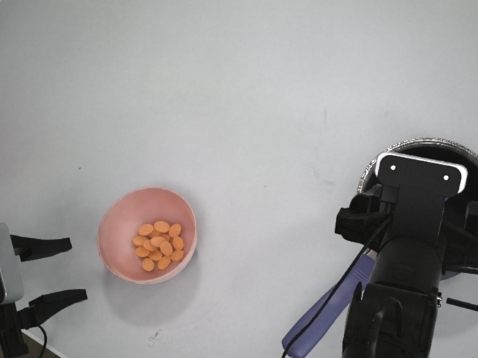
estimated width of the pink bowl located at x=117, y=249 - 127 mm
